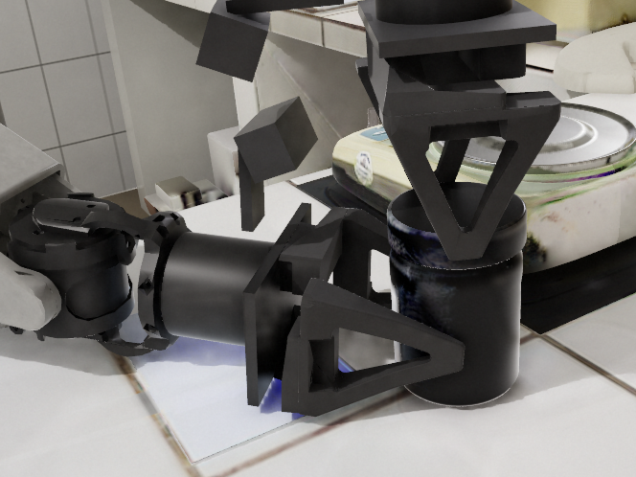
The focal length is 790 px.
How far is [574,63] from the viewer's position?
0.865 metres

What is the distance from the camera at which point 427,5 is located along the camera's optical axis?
30.6 centimetres

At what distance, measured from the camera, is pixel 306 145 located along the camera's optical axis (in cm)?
38.0

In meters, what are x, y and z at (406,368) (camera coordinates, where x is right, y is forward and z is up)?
(0.042, 0.372, -0.061)

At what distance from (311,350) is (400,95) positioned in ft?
0.447

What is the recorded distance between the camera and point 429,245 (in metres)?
0.349

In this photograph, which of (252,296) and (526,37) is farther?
(252,296)

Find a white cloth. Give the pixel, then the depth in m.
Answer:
(601, 59), 0.866 m

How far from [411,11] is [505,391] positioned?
0.626 feet

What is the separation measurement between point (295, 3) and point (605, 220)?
268 millimetres

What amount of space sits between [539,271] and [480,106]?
233mm

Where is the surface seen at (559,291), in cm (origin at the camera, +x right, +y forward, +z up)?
(14.6, 47.8, -3.2)

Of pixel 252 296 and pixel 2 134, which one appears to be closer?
pixel 252 296

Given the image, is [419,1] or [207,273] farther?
[207,273]

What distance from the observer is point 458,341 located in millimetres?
366

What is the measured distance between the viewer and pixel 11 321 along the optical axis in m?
0.414

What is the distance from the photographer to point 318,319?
35.5cm

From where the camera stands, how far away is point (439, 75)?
0.379 meters
